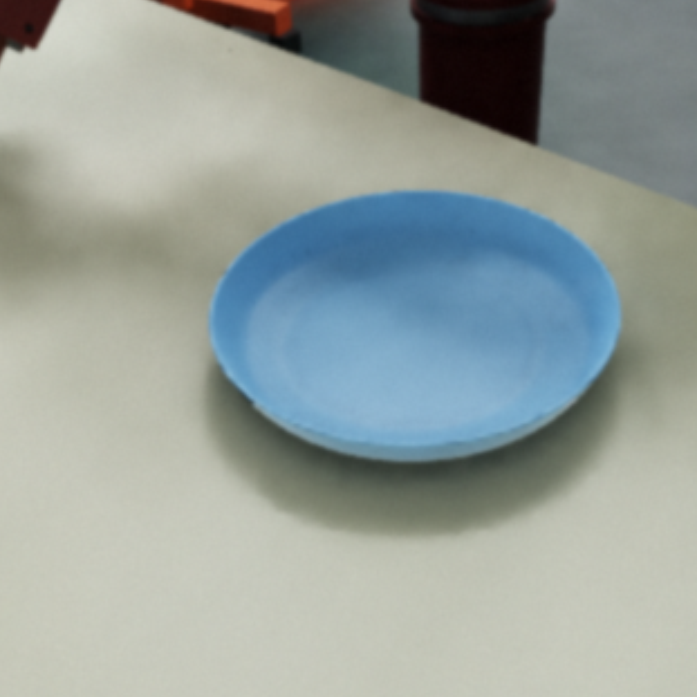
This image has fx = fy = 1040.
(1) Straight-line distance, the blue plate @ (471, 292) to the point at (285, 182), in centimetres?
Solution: 16.0 cm.
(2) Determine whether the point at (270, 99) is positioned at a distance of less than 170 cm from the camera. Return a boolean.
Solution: True
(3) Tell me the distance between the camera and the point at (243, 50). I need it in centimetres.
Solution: 78.1 cm.
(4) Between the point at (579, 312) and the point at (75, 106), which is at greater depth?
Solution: The point at (75, 106).
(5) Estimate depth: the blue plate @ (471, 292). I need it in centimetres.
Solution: 53.4 cm.
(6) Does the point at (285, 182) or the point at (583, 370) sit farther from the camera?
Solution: The point at (285, 182).
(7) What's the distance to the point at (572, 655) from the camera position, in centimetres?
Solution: 37.5 cm.
